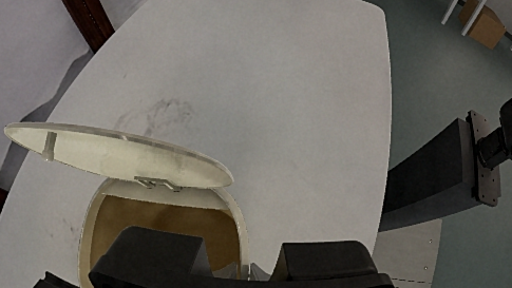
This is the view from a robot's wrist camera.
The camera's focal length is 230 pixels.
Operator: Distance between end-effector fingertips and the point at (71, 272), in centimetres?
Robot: around 29.8 centimetres
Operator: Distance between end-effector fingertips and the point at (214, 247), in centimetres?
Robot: around 13.7 centimetres
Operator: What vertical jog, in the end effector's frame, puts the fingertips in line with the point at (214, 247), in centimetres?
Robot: 8.6 centimetres down
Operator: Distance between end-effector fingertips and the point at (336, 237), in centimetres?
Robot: around 17.5 centimetres
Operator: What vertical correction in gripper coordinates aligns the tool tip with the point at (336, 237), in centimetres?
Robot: 7.9 centimetres down
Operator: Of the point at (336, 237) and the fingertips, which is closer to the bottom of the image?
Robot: the fingertips
